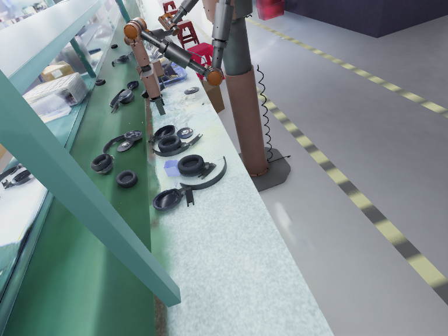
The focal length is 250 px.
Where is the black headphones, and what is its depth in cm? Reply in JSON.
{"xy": [102, 160], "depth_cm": 113.7}
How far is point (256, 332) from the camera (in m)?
0.545
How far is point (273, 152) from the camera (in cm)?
205.8
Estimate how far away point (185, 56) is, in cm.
90.7
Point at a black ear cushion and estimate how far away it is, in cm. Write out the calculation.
Pixel: (125, 178)
Edge pixels: (118, 185), (135, 173)
Size in the image = sqrt((135 - 118)^2 + (185 - 173)^2) = 21 px
True size ≈ 8.1 cm
Distance from the camera = focal length * true size / size in the image = 250 * 8.1 / 21 = 96.4 cm
